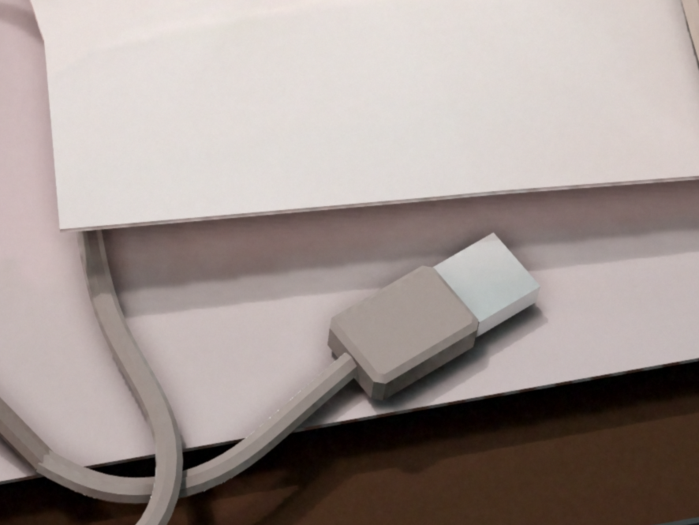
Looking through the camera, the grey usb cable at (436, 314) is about 37 centimeters away.
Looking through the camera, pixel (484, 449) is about 38 centimeters away.
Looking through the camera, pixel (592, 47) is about 39 centimeters away.
